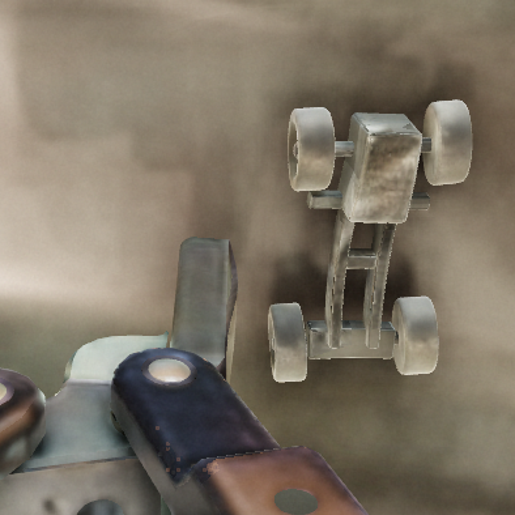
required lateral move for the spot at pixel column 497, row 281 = right
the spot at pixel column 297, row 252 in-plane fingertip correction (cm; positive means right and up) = -1.5, 0.3
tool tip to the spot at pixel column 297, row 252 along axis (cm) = 1.2
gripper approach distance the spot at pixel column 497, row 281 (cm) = 1.3
